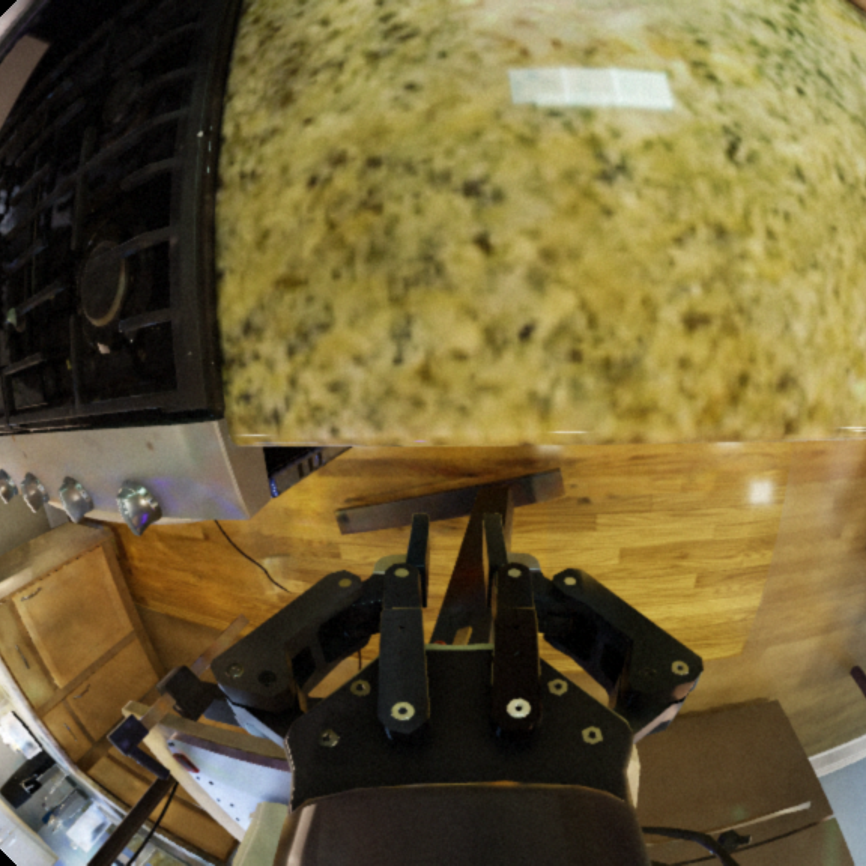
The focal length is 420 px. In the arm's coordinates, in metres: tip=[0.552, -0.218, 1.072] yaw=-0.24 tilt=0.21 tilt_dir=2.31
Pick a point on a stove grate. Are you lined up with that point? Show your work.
Stove grate: at (193, 160)
Going straight down, the gripper lands at: (512, 369)
Error right in the image ≈ -0.195 m
Error up in the image ≈ 0.222 m
Image right, in the arm's axes = (cos(yaw), sin(yaw)) = (cos(-0.24), sin(-0.24)) = (0.971, -0.238)
Image up, in the arm's axes = (-sin(yaw), cos(yaw)) = (0.238, 0.971)
Move = error right × image right + error up × image up = -0.195 × (0.971, -0.238) + 0.222 × (0.238, 0.971) = (-0.137, 0.262) m
New position = tip + move = (0.552, -0.218) + (-0.137, 0.262) = (0.415, 0.044) m
Length of the move = √((-0.137)² + 0.262²) = 0.296 m
Lined up (within 0.02 m)? 0.296 ≥ 0.02, so no
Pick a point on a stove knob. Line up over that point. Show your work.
Stove knob: at (131, 505)
Going straight down, the gripper lands at: (512, 369)
Error right in the image ≈ -0.286 m
Error up in the image ≈ -0.041 m
Image right, in the arm's axes = (cos(yaw), sin(yaw)) = (cos(-0.24), sin(-0.24)) = (0.971, -0.238)
Image up, in the arm's axes = (-sin(yaw), cos(yaw)) = (0.238, 0.971)
Move = error right × image right + error up × image up = -0.286 × (0.971, -0.238) + (-0.041) × (0.238, 0.971) = (-0.287, 0.028) m
New position = tip + move = (0.552, -0.218) + (-0.287, 0.028) = (0.265, -0.190) m
Length of the move = √((-0.287)² + 0.028²) = 0.288 m
Lined up before moving (within 0.02 m)? 0.288 ≥ 0.02, so no
